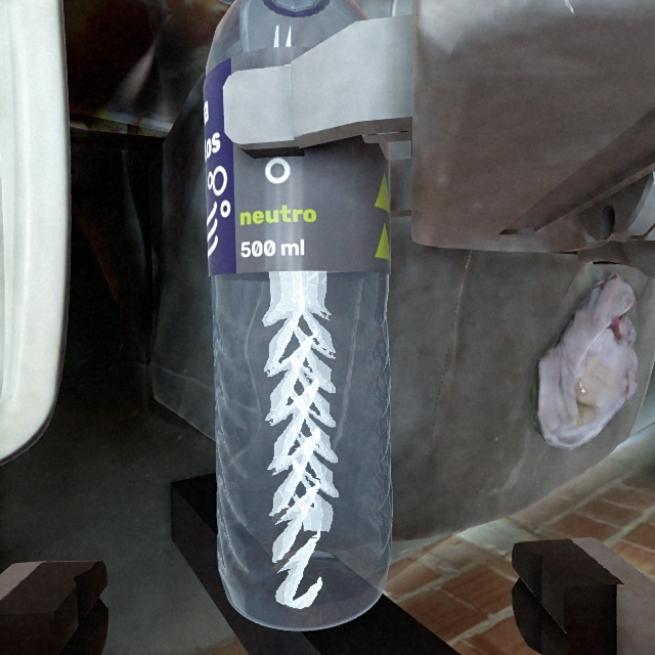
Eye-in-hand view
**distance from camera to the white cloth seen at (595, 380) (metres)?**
Approx. 0.573 meters

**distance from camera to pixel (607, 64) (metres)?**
Approx. 0.062 meters

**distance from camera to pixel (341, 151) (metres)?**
Approx. 0.127 meters

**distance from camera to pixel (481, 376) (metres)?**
Approx. 0.455 meters

